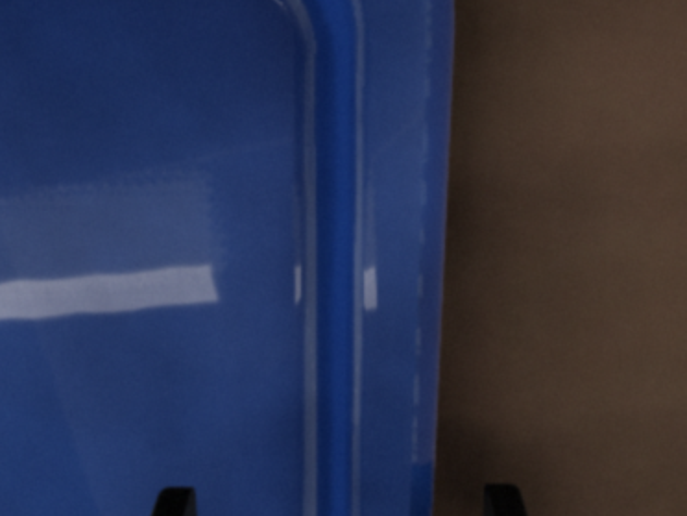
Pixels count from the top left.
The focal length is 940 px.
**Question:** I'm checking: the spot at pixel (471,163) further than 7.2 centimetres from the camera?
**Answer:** yes

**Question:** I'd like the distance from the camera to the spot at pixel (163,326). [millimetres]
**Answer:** 190

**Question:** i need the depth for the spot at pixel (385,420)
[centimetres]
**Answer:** 15.5

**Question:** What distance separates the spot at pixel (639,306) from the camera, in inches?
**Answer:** 6.6

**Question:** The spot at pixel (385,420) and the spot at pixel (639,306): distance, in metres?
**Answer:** 0.052

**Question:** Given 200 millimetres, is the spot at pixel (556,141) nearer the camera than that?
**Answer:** yes

